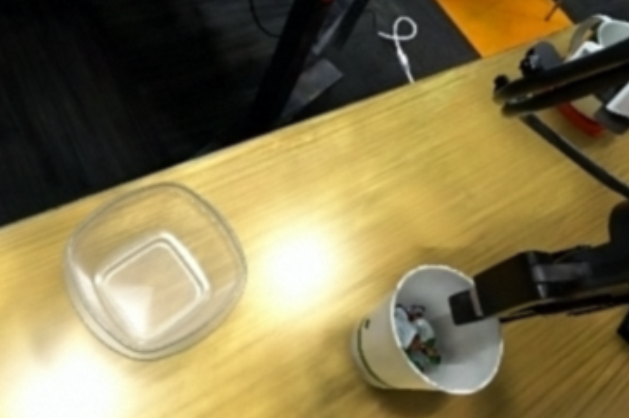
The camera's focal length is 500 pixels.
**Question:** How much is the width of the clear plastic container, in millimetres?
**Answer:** 121 mm.

